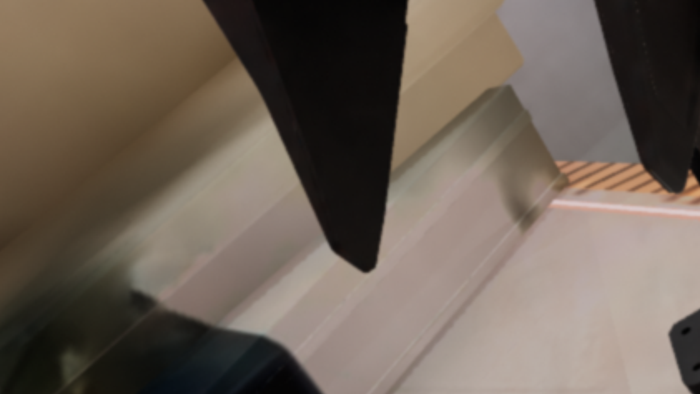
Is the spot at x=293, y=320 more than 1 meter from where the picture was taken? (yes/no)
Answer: Yes.
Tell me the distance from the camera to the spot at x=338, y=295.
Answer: 1.84 meters.
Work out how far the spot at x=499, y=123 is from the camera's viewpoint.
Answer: 2.02 meters.
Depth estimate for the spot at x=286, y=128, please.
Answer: 0.29 meters.
